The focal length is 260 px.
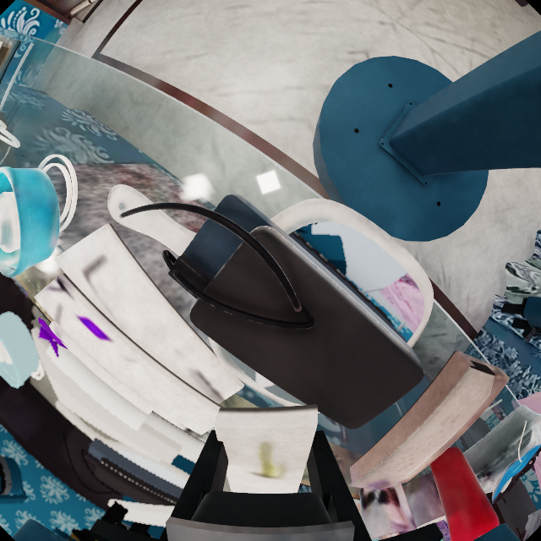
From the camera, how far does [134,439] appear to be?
0.584ft

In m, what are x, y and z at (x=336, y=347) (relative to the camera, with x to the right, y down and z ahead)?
(0.034, 0.041, 0.127)

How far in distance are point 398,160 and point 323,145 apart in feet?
0.67

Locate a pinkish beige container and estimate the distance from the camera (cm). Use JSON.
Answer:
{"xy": [448, 405], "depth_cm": 15.9}

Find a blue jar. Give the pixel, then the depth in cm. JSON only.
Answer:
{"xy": [29, 219], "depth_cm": 13.0}

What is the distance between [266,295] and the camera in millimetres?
122

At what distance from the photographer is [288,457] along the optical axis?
98 mm

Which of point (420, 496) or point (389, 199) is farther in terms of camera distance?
point (389, 199)

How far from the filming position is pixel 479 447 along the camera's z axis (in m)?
0.20

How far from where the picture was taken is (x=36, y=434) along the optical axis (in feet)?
0.37

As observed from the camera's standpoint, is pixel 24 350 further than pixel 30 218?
Yes

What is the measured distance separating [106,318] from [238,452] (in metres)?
0.16

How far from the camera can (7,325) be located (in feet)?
0.51

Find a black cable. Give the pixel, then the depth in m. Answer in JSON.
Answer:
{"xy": [257, 319], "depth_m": 0.112}

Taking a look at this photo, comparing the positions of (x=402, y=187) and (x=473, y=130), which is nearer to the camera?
(x=473, y=130)

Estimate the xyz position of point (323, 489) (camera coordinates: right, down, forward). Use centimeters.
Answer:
(1.9, 8.0, 6.8)

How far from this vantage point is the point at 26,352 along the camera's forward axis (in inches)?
6.21

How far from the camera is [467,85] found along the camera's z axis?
0.24m

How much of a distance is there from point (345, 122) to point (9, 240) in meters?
0.70

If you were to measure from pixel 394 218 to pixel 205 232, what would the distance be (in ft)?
2.05
